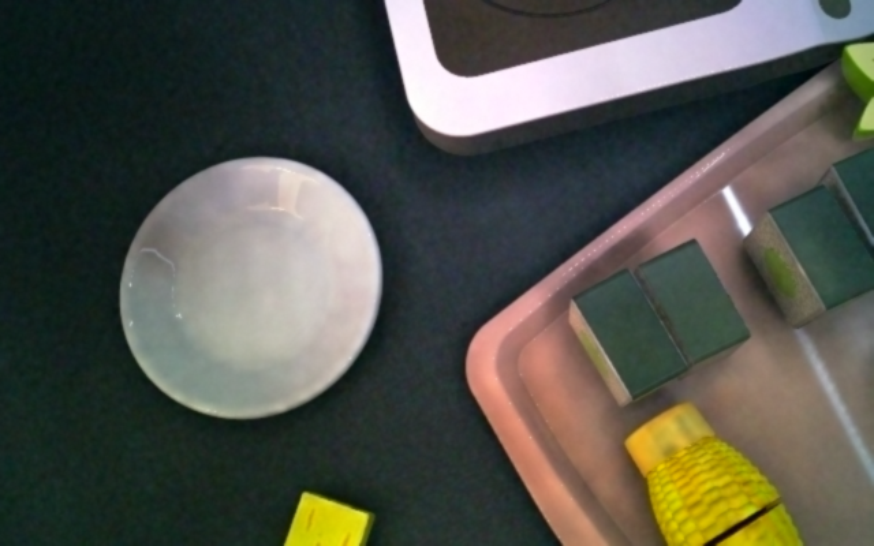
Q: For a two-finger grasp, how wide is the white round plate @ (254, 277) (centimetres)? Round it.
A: 10 cm
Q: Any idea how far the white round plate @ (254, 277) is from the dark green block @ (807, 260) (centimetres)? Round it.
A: 19 cm
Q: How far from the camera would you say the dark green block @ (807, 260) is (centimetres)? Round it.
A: 29 cm
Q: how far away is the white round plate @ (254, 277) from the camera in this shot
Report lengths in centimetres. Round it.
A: 35 cm
